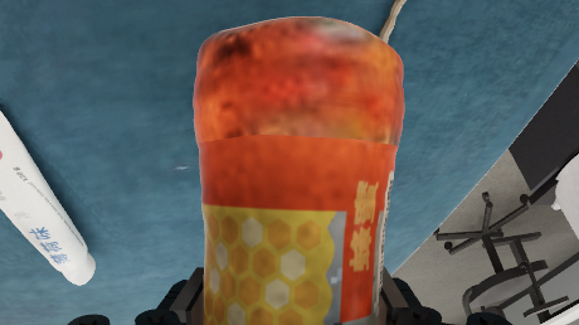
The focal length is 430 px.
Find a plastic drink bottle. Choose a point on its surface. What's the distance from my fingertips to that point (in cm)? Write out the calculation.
Where the fingertips would meet: pixel (289, 294), depth: about 15.5 cm
Plastic drink bottle: pixel (283, 320), depth: about 11.2 cm
Forward = object depth - fingertip depth = 11.2 - 15.5 = -4.3 cm
Right of the fingertips: about -0.2 cm
Down from the fingertips: about -0.1 cm
Straight-line distance = sqrt(forward^2 + right^2 + down^2) = sqrt((-4.3)^2 + (-0.2)^2 + (-0.1)^2) = 4.3 cm
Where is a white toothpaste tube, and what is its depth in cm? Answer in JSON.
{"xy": [4, 171], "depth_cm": 22.8}
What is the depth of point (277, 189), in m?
0.11
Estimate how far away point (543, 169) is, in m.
0.43
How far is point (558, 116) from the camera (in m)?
0.40
